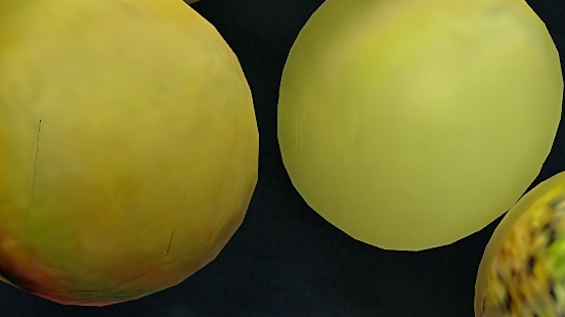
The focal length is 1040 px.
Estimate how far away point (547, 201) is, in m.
0.112
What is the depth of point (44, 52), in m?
0.082
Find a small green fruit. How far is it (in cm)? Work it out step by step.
Pixel: (447, 93)
Edges: (310, 16), (526, 189)
Size in pixels = sqrt((526 - 310)^2 + (189 - 16)^2) = 277 px
Physical size: about 2.9 cm
Depth = focal length * physical size / size in pixels = 1040 * 2.9 / 277 = 10.9 cm
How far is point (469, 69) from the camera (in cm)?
10.2
